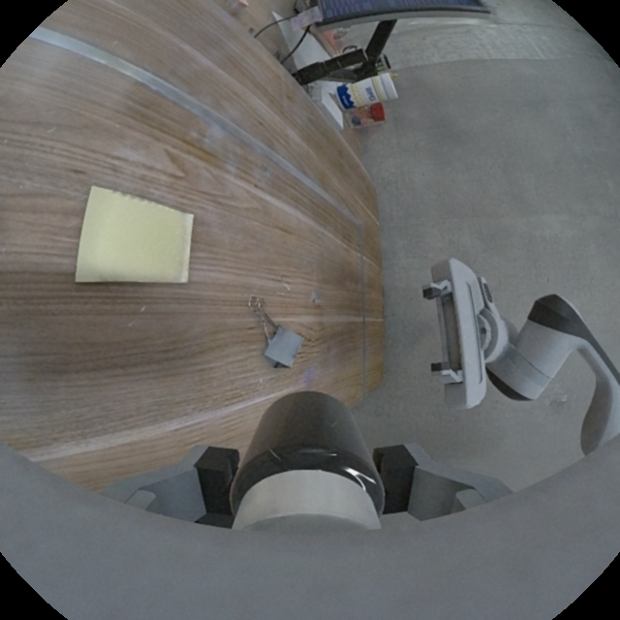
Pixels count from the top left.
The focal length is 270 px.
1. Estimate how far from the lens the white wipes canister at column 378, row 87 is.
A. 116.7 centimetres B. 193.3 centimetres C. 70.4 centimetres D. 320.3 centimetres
C
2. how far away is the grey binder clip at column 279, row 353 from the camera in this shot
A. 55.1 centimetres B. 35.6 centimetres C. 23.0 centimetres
B
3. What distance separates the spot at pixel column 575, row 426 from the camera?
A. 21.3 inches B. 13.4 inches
A
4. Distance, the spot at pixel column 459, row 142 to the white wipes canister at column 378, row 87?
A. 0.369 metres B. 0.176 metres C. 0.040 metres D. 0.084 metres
A
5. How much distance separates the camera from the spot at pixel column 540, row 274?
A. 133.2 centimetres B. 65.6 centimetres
B
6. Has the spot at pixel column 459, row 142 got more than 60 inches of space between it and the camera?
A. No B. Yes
A
